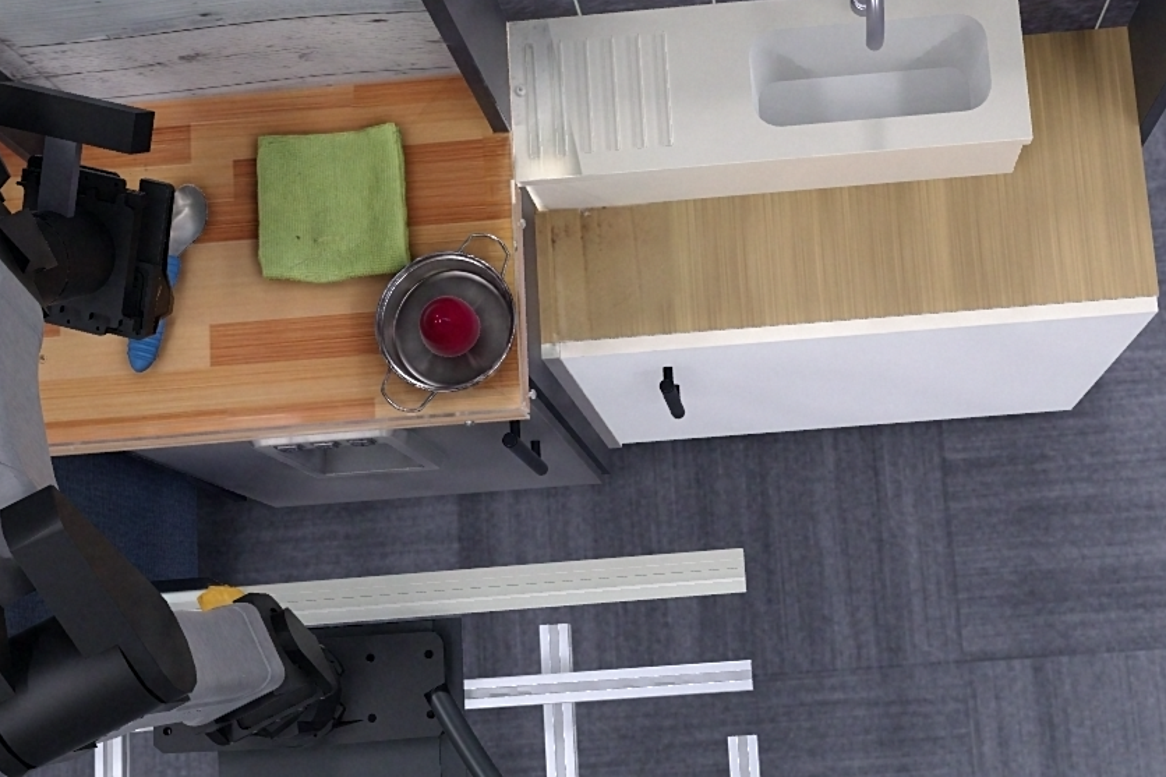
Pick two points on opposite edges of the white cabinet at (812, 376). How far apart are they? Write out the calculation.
Real span ≈ 45.4 cm
Edges: (586, 394), (1121, 352)
Apparent span = √((1121 − 586)² + (394 − 352)²) = 537 px
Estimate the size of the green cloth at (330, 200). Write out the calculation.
Real span ≈ 11.0 cm
Edges: (326, 134), (336, 281)
Apparent span = √((336 − 326)² + (281 − 134)²) = 147 px
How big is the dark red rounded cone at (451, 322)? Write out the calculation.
Real span ≈ 4.2 cm
Edges: (426, 348), (469, 305)
Apparent span = √((469 − 426)² + (348 − 305)²) = 61 px
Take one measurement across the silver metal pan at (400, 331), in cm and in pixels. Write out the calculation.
Real span ≈ 9.8 cm
Edges: (375, 329), (515, 315)
Apparent span = √((515 − 375)² + (329 − 315)²) = 141 px
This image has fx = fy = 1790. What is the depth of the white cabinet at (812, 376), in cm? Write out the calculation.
Depth = focal length × real span / apparent span = 1790 × 45.4 / 537 = 151.3 cm
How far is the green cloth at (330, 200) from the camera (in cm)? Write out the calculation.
Depth = focal length × real span / apparent span = 1790 × 11.0 / 147 = 133.9 cm
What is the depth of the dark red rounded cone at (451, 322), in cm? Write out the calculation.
Depth = focal length × real span / apparent span = 1790 × 4.2 / 61 = 123.2 cm
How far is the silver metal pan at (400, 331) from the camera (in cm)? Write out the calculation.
Depth = focal length × real span / apparent span = 1790 × 9.8 / 141 = 124.4 cm
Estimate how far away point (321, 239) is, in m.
1.276
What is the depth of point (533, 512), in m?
1.844
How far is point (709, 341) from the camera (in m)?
1.372
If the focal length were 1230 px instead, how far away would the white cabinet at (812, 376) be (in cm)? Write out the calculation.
Depth = focal length × real span / apparent span = 1230 × 45.4 / 537 = 104.0 cm
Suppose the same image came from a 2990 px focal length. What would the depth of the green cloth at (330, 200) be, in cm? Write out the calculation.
Depth = focal length × real span / apparent span = 2990 × 11.0 / 147 = 223.7 cm
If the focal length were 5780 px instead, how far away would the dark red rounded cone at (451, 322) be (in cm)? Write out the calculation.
Depth = focal length × real span / apparent span = 5780 × 4.2 / 61 = 398.0 cm
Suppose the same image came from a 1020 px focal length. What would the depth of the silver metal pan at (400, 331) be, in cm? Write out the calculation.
Depth = focal length × real span / apparent span = 1020 × 9.8 / 141 = 70.9 cm
